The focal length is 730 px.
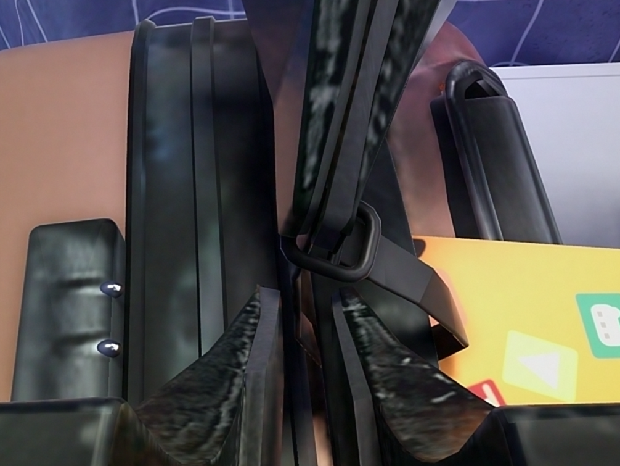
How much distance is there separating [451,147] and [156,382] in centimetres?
11.0

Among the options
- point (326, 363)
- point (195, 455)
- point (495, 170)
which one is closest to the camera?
point (195, 455)

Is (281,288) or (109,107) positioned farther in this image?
(109,107)

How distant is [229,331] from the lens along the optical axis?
11.6cm

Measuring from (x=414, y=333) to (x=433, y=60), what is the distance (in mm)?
113

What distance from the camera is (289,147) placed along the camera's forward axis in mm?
117

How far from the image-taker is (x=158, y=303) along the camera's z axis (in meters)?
0.197

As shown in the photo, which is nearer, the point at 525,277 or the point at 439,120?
the point at 525,277

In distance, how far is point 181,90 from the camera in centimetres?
23.6

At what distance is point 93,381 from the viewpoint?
17.1 cm

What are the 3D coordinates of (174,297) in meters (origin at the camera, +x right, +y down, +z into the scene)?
(-0.037, 0.018, 0.198)

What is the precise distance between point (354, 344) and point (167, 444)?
41 mm

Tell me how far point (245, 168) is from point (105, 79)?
0.062 metres

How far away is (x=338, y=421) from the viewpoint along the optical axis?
135 mm

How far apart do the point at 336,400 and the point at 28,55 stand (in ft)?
0.602

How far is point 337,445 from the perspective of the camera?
0.154 meters

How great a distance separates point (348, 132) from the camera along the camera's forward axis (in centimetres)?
11.0

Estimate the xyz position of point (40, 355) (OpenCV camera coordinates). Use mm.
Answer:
(-65, 29, 175)

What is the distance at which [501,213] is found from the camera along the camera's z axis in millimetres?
208

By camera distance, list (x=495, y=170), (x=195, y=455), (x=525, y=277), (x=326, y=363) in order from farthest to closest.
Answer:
(x=495, y=170) > (x=525, y=277) > (x=326, y=363) > (x=195, y=455)

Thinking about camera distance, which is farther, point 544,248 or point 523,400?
point 544,248

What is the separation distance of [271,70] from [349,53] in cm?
3.0

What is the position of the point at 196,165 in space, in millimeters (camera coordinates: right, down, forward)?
(-34, -20, 218)
